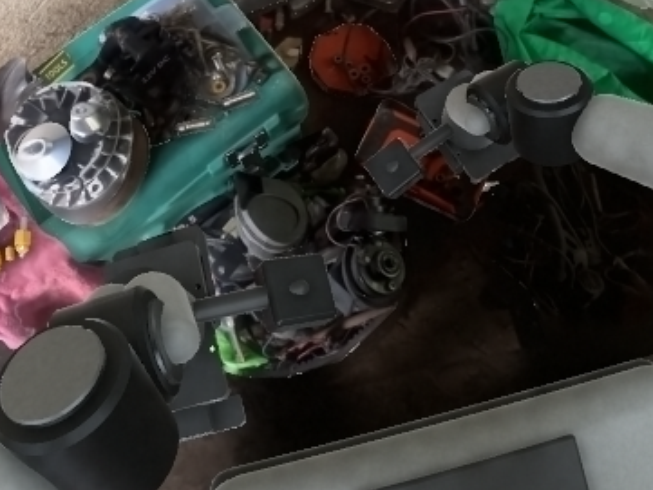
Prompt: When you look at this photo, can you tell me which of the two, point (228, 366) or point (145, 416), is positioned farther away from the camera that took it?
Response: Point (228, 366)

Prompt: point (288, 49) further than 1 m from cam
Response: No

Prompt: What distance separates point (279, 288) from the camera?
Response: 0.406 m

